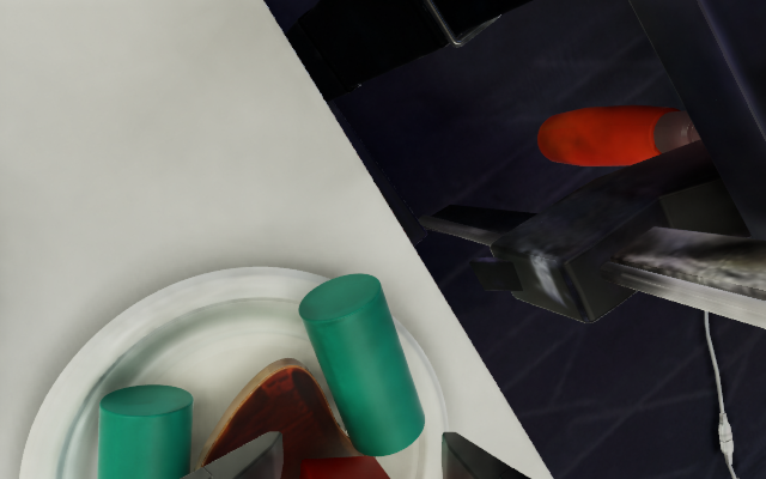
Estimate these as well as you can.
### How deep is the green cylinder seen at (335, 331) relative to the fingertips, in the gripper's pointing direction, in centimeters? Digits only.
2.8

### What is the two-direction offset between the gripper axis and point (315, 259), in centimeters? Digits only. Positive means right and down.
(-2.0, -3.1)

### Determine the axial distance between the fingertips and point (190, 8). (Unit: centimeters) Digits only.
7.5

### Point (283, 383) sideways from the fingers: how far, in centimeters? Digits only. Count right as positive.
-3.1

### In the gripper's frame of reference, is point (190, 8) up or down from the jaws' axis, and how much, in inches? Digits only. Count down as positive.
-4.8

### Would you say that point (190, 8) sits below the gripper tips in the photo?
No

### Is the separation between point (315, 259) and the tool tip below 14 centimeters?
Yes

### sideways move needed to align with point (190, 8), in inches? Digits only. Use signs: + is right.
-2.4

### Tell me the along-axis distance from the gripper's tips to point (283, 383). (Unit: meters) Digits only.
0.048

